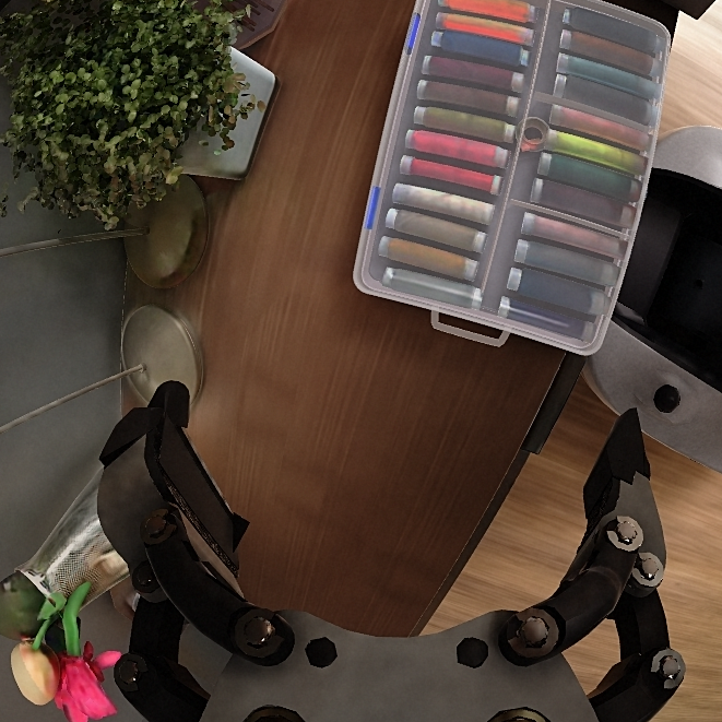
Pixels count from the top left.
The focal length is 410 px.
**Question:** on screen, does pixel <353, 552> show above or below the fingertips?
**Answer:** below

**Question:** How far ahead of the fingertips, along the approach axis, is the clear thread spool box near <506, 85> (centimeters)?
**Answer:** 16.0

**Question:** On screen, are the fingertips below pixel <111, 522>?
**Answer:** no

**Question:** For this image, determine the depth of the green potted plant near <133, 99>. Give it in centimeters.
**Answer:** 13.5

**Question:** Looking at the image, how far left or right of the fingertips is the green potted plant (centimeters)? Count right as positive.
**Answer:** -13.2

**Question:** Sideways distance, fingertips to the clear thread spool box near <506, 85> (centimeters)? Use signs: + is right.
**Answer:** +5.9

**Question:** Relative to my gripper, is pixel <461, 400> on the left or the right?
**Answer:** right

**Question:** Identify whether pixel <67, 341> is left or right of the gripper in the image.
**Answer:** left

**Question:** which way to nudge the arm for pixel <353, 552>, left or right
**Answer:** left

